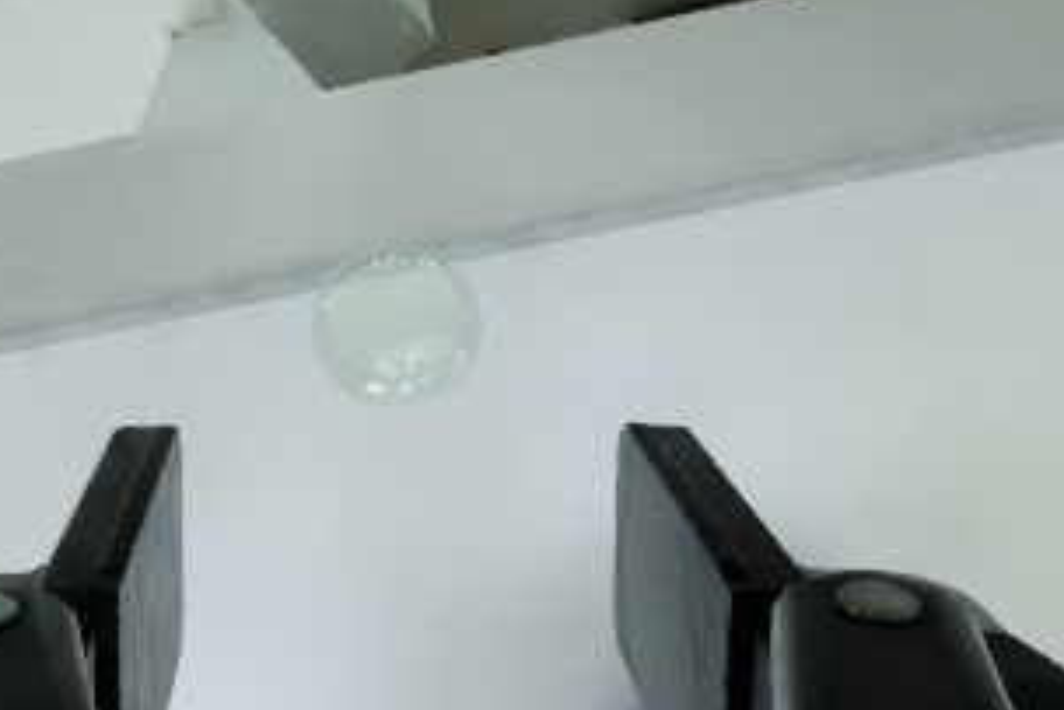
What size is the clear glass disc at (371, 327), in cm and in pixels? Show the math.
Real span ≈ 1.9 cm
Opposite edges: (311, 327), (483, 327)
Apparent span = 483 - 311 = 172 px
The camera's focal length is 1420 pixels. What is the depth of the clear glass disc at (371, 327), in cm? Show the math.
Distance = focal length · real span / apparent span = 1420 · 1.9 / 172 = 15.7 cm
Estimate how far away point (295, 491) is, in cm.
17.1
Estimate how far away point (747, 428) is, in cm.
16.7
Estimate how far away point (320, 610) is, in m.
0.18
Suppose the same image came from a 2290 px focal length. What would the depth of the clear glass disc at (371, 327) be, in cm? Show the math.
Distance = focal length · real span / apparent span = 2290 · 1.9 / 172 = 25.3 cm
